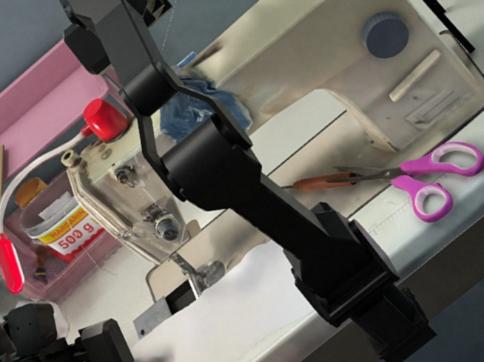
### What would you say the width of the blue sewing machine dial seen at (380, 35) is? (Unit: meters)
In reality, the blue sewing machine dial seen at (380, 35) is 0.05 metres wide.

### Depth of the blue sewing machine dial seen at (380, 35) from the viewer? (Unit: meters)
The camera's distance to the blue sewing machine dial seen at (380, 35) comes out to 2.10 metres.

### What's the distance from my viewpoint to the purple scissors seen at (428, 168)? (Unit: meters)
The purple scissors seen at (428, 168) appear at a camera distance of 2.13 metres.

